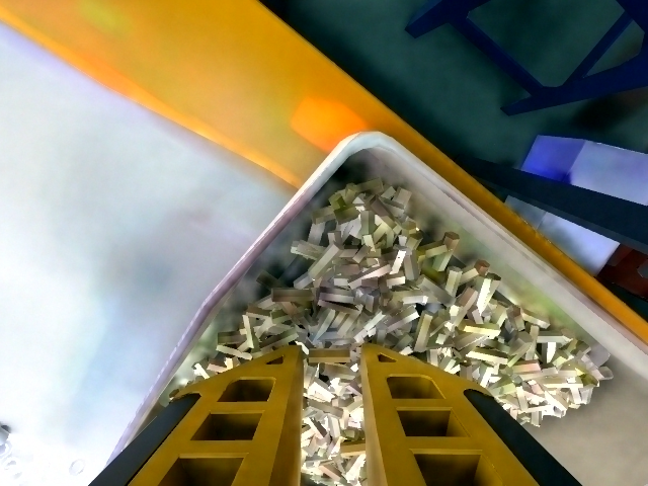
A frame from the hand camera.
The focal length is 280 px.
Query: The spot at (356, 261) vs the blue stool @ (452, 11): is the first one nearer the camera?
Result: yep
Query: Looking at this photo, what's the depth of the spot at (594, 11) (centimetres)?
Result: 66.7 centimetres
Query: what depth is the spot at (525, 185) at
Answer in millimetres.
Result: 519 millimetres
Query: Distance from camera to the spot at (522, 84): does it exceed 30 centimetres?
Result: yep
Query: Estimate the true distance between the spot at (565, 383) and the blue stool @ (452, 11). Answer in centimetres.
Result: 66.9 centimetres
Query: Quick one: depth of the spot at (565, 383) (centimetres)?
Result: 10.1 centimetres
